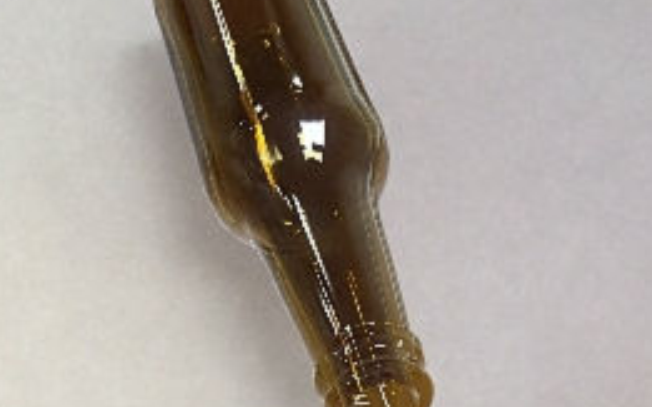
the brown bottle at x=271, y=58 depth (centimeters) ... 41
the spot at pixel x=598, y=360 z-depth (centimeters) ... 40
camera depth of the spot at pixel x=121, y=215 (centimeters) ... 44
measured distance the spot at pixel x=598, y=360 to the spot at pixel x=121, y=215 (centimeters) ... 14
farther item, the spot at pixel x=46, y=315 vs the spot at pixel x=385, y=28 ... spot at pixel x=385, y=28
